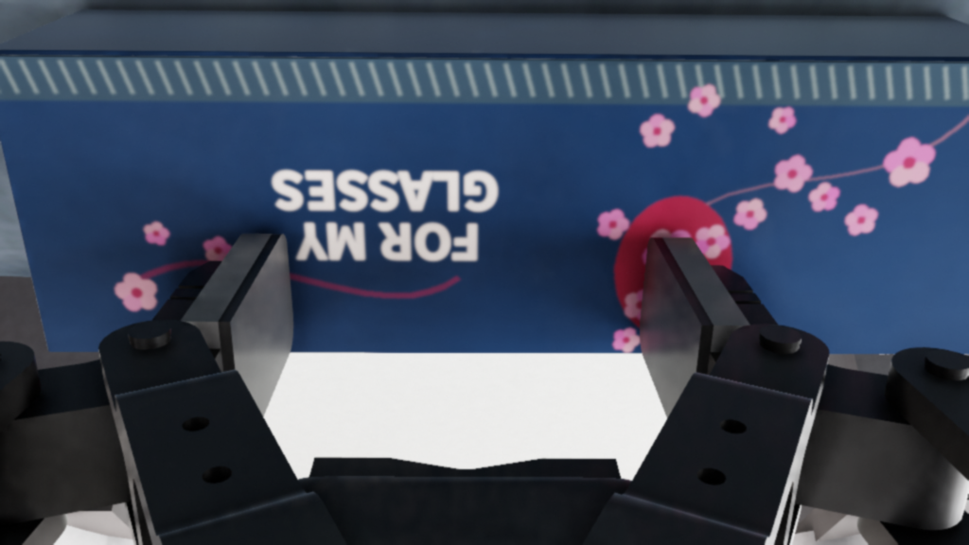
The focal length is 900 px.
Input: Specify the displacement of the fingertips to the spot at (404, 33), resolved along the gripper's left-right, up-down and forward-back axes.
Output: 11 millimeters to the left / 41 millimeters up / 17 millimeters forward
Input: From the tips of the fingers, how far forward along the approach axis is the spot at (408, 19)?
Output: 31 millimeters
Input: For a straight-on approach to the spot at (408, 19), what lateral and vertical repositioning does the gripper need first?
Output: 11 millimeters to the left / 42 millimeters up
Input: The spot at (21, 306) - right of the hand or not?
Output: no
